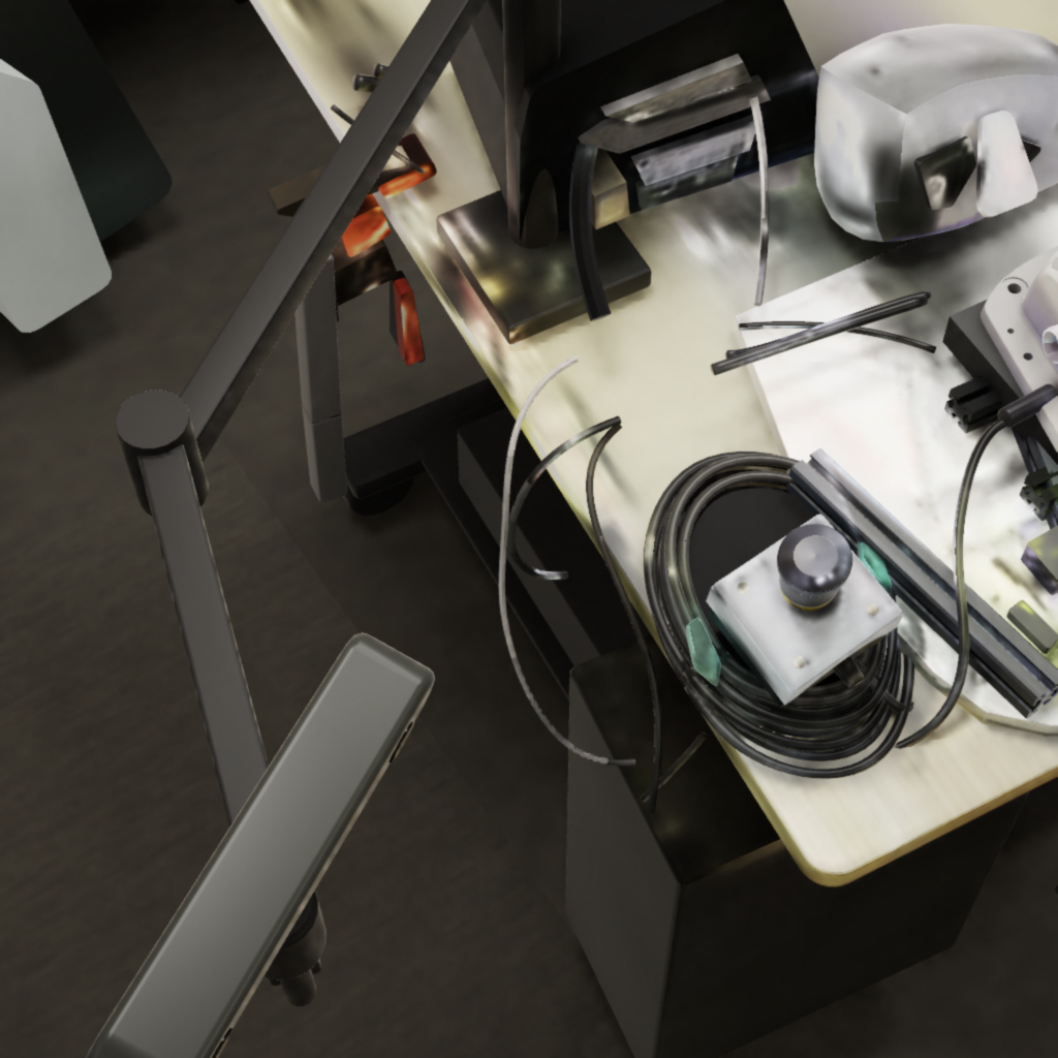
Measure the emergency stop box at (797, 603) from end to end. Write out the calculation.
Real size ≈ 9.5 cm
Endpoints: (759, 553), (858, 682)
Apparent size = √((858 - 759)² + (682 - 553)²) = 163 px
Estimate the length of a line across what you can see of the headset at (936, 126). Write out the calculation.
Real size ≈ 13.7 cm
Endpoints: (936, 24), (936, 233)
Apparent size = 233 - 24 = 209 px
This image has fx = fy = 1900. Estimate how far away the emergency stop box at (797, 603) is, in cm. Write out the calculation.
Depth = focal length × real size / apparent size = 1900 × 9.5 / 163 = 110.7 cm
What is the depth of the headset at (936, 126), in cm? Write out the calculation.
Depth = focal length × real size / apparent size = 1900 × 13.7 / 209 = 124.5 cm
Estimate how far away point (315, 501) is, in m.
2.161
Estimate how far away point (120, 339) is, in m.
2.291
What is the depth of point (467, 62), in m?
1.315
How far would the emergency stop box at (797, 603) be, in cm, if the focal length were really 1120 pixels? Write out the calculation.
Depth = focal length × real size / apparent size = 1120 × 9.5 / 163 = 65.3 cm
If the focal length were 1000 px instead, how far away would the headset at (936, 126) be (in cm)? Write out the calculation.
Depth = focal length × real size / apparent size = 1000 × 13.7 / 209 = 65.6 cm
